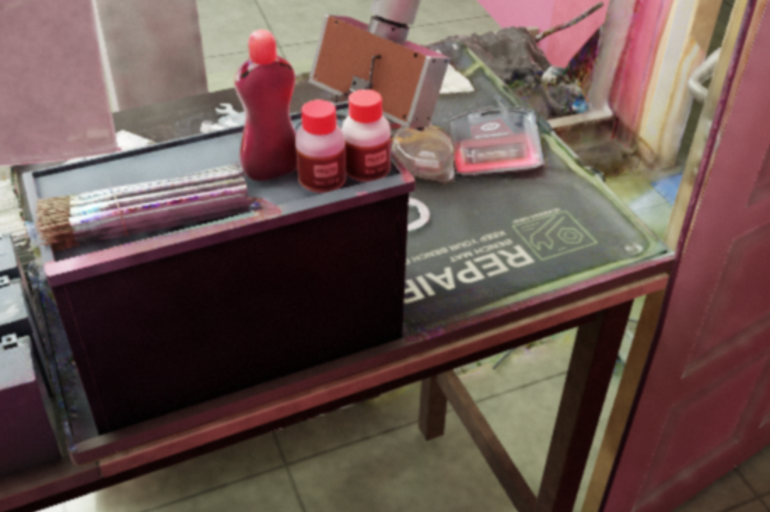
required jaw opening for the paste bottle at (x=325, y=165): 1.5 inches
